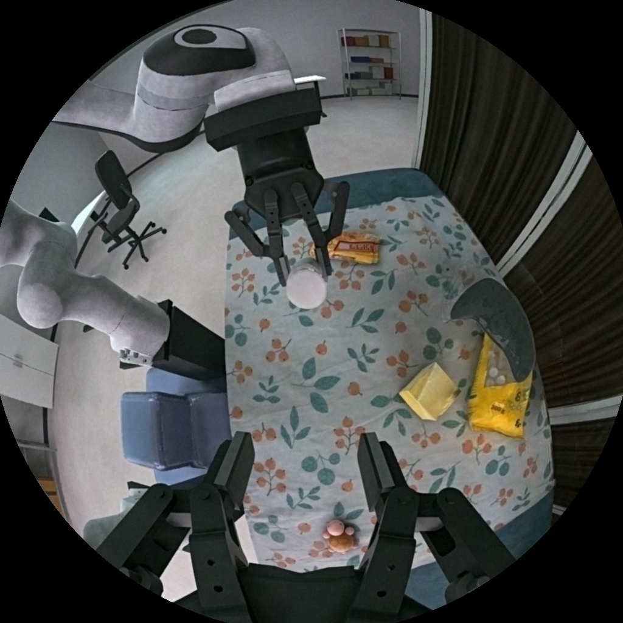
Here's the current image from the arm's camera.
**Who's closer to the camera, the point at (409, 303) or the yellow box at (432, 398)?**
yellow box at (432, 398)

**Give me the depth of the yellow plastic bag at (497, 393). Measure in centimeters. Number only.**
28.8

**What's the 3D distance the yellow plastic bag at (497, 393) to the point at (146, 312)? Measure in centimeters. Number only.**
75.9

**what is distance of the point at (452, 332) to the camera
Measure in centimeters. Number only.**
39.3

